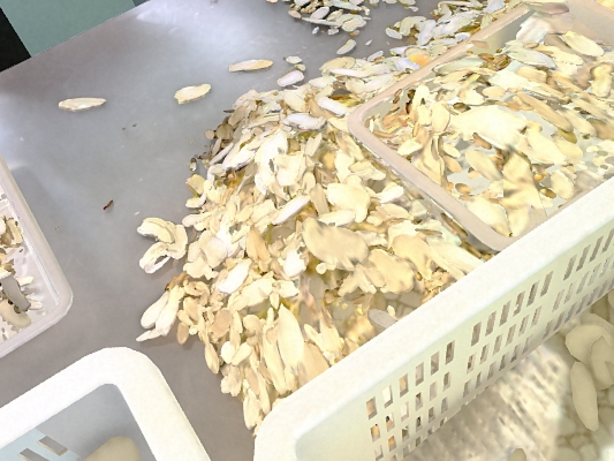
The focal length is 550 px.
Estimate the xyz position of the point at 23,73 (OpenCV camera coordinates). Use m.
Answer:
(-0.384, -0.213, 0.745)

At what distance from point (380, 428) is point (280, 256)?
18.8 centimetres

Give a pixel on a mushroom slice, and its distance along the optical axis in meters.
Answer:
(15,320), 0.539 meters

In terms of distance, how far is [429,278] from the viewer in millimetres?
434

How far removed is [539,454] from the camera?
0.404 meters

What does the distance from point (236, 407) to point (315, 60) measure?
17.60 inches

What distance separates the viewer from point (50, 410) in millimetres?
305

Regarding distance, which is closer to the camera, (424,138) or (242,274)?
(424,138)

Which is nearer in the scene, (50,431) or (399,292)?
(50,431)

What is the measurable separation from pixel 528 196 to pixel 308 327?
0.682ft

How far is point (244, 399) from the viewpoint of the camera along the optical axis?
0.491 metres

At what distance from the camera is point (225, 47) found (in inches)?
29.30

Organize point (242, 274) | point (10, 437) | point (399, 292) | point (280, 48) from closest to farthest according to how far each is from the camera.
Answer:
point (10, 437) → point (399, 292) → point (242, 274) → point (280, 48)

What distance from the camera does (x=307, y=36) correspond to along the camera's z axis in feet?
2.445

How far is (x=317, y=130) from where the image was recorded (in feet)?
1.680

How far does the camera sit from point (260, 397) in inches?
18.59

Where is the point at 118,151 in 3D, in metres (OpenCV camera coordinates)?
(-0.227, -0.095, 0.662)

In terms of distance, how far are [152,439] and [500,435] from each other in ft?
0.829
